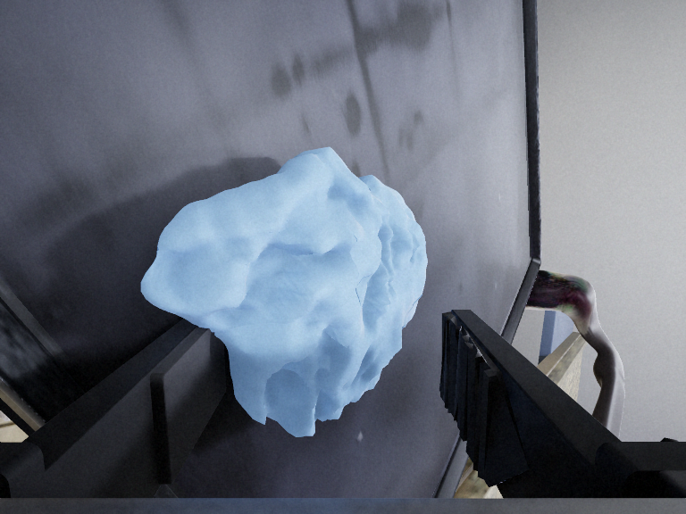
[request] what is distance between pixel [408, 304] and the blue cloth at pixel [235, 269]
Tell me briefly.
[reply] My estimate is 88 millimeters.
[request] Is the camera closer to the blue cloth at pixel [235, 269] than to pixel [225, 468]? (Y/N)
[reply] Y.
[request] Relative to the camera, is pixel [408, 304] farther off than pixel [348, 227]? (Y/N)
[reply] Y.
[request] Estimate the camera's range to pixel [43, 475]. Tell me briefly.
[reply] Close to 59 millimeters.
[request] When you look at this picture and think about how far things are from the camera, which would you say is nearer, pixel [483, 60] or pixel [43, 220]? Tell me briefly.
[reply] It looks like pixel [43, 220] is nearer.
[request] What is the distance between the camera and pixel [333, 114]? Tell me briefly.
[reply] 196 millimeters from the camera.
